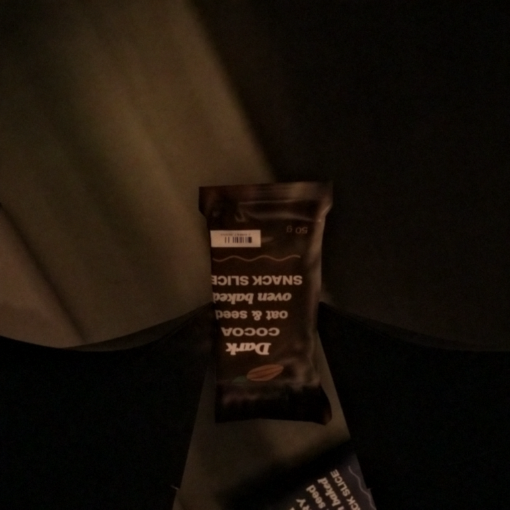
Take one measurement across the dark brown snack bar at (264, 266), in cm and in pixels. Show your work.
Real size ≈ 13.5 cm
Edge pixels: (264, 419), (265, 183)
Size in the image = √((265 − 264)² + (419 − 183)²) = 236 px
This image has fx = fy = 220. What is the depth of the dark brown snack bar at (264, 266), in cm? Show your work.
Depth = focal length × real size ÷ size in the image = 220 × 13.5 ÷ 236 = 12.6 cm
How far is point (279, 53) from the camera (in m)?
0.14
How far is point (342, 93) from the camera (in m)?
0.14
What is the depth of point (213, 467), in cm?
16.2
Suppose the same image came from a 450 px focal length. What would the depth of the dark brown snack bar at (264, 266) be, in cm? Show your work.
Depth = focal length × real size ÷ size in the image = 450 × 13.5 ÷ 236 = 25.7 cm
